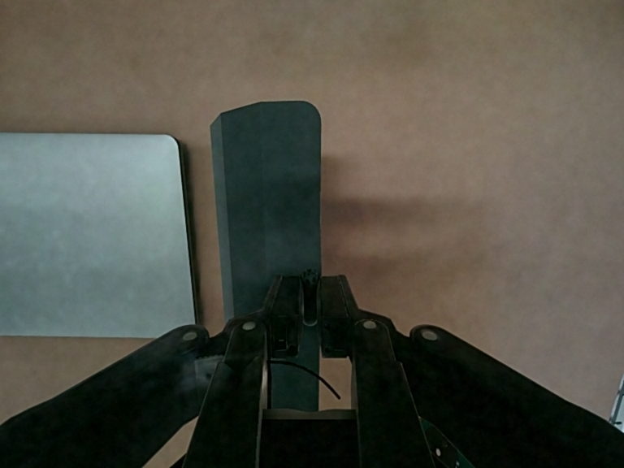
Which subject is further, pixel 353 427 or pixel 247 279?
pixel 247 279

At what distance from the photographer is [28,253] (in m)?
0.237

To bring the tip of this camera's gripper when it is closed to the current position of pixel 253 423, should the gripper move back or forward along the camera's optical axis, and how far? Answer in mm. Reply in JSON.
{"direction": "back", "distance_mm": 96}

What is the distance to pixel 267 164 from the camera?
0.131m

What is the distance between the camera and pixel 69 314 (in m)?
0.250

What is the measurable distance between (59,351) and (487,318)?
19.78 inches

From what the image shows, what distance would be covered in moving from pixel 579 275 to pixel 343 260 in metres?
0.259

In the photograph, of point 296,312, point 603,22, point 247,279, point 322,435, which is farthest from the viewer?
point 603,22

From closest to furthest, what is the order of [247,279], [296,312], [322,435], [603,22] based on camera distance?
[322,435], [296,312], [247,279], [603,22]

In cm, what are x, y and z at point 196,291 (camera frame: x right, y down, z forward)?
(-13.0, 6.4, 26.0)

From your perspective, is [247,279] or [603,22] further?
[603,22]

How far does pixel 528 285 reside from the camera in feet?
0.840

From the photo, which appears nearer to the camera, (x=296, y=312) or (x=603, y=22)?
(x=296, y=312)

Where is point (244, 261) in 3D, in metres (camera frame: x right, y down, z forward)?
(-0.044, 0.018, 0.152)

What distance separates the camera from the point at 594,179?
234 mm

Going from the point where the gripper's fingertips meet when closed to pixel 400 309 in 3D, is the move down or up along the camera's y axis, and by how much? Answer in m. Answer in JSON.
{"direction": "down", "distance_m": 0.050}

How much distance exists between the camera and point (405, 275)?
0.836ft

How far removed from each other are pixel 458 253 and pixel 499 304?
0.079 metres

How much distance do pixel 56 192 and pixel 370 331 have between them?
12.32 inches

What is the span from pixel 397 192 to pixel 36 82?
366 mm

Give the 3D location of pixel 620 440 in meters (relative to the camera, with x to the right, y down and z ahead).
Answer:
(0.060, 0.040, 0.045)

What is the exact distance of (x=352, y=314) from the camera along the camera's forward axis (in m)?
0.097

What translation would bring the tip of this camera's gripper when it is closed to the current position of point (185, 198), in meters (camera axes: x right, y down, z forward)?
(-0.125, -0.070, 0.091)

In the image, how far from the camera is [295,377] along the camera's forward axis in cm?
15.5

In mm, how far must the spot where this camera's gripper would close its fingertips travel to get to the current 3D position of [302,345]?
39

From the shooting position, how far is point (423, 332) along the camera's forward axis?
0.077 metres

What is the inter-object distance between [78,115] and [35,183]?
0.251ft
